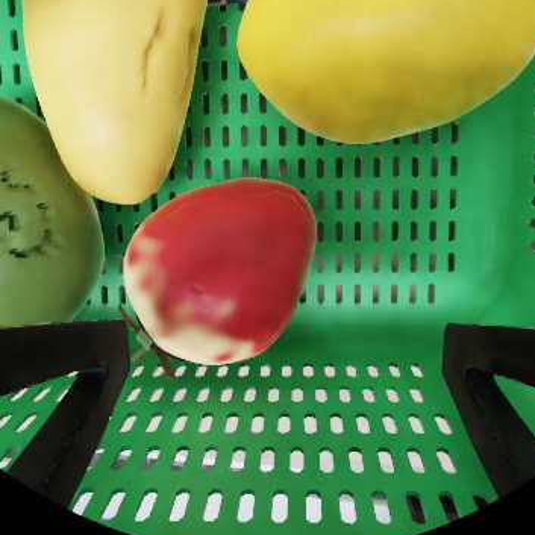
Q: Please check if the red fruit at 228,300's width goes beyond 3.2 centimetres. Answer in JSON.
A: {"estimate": true}
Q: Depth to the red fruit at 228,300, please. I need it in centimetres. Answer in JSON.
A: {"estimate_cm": 9.8}
